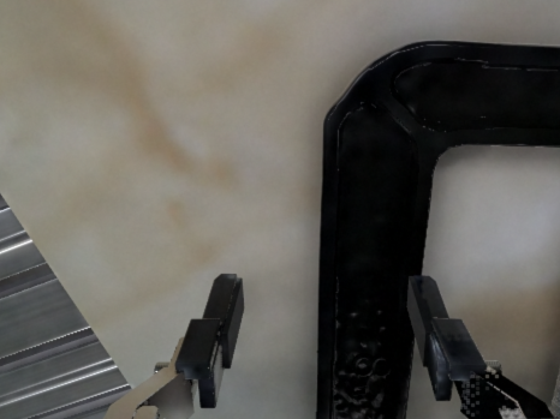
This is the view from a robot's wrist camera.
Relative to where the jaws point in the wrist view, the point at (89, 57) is nine centimetres up.
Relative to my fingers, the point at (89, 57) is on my left.
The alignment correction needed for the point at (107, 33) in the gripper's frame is nine centimetres left and ten centimetres up.
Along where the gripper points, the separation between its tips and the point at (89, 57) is three centimetres.
